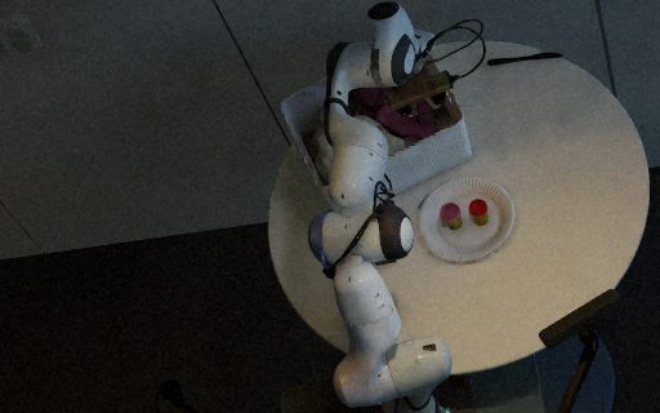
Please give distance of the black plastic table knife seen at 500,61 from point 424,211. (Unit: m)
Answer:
0.46
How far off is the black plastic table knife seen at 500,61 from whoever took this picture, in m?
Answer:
3.79
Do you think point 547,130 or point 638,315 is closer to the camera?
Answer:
point 547,130
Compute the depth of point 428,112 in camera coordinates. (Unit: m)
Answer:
3.68
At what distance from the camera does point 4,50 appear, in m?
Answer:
4.25
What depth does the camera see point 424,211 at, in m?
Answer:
3.60
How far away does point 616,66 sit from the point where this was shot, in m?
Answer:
4.33
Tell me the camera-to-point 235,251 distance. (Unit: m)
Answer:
5.04
